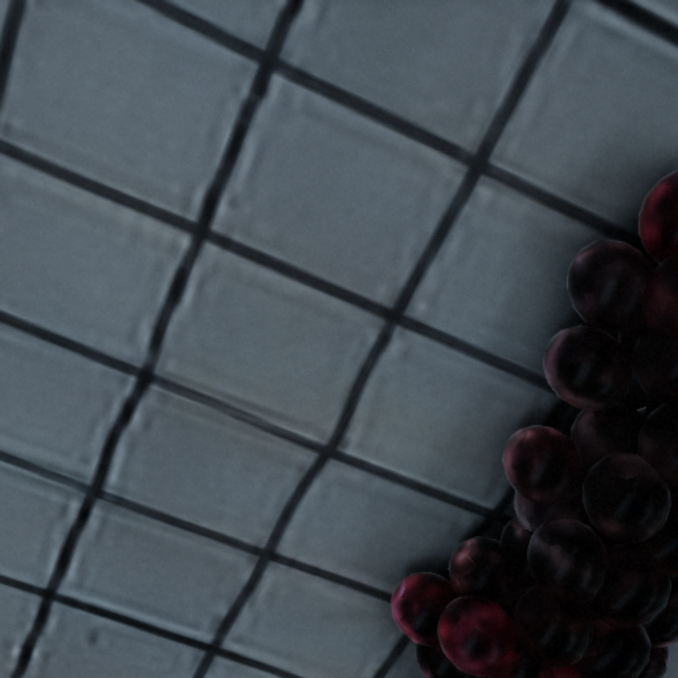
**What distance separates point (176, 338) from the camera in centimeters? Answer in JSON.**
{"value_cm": 17.3}

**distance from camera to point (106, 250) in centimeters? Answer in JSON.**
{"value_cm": 16.5}

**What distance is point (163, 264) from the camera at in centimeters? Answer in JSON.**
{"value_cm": 16.6}

